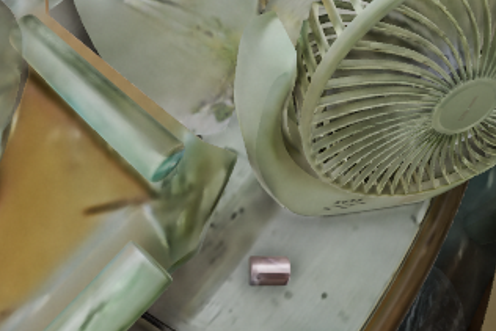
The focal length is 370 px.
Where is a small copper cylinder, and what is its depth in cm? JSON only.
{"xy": [262, 276], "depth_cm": 22.4}
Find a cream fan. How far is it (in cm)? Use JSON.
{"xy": [462, 55], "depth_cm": 13.9}
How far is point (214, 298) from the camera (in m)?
0.235
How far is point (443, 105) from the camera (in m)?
0.145
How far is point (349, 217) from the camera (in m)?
0.259
